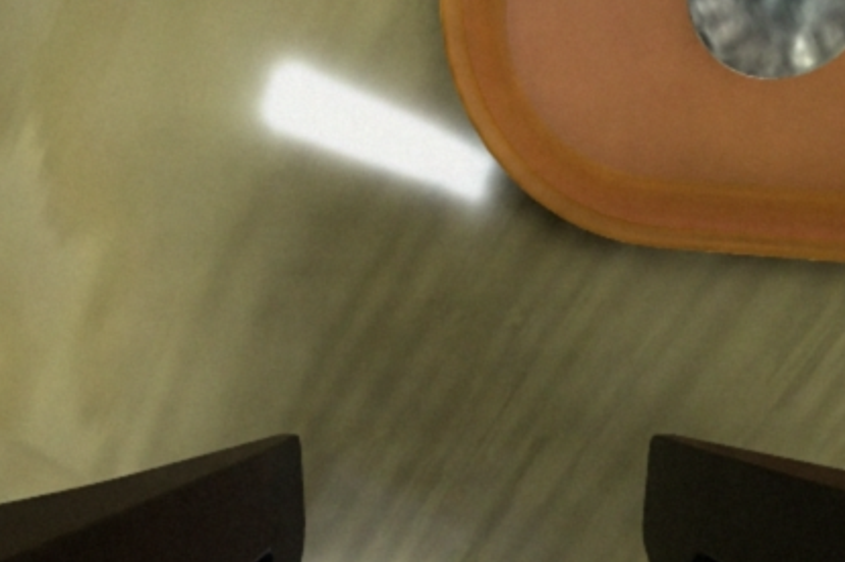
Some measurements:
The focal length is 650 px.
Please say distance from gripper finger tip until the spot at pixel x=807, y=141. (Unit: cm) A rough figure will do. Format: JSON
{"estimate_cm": 7}
